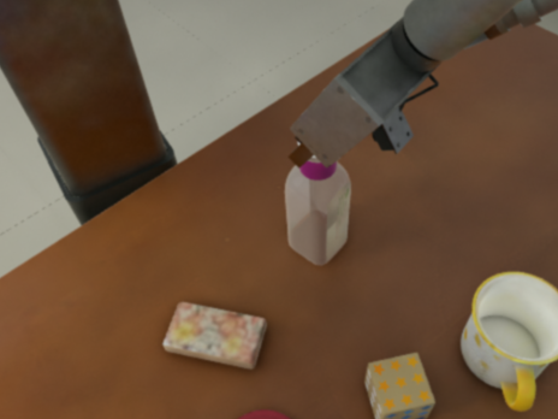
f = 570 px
Looking at this photo, what's the depth of the plastic drink bottle at 318,222 in mm?
Answer:
621 millimetres
So how far away from us is the point at 156,253 in this picture in mm?
Answer:
724 millimetres
Need the farther of the puzzle cube at 392,403 and the point at 366,270 from the camera.
Answer:
The point at 366,270
In terms of distance to the camera, which is greater: the point at 11,376 or the point at 171,82?
Answer:
The point at 171,82
farther from camera: the point at 493,101 than the white mug at 509,338?
Answer:
Yes
camera to the small patterned box at 194,336 distance pls
In mm, please.
Answer:
633 millimetres
From where this photo was taken, how far away is the point at 64,88 in mm?
Answer:
659 millimetres
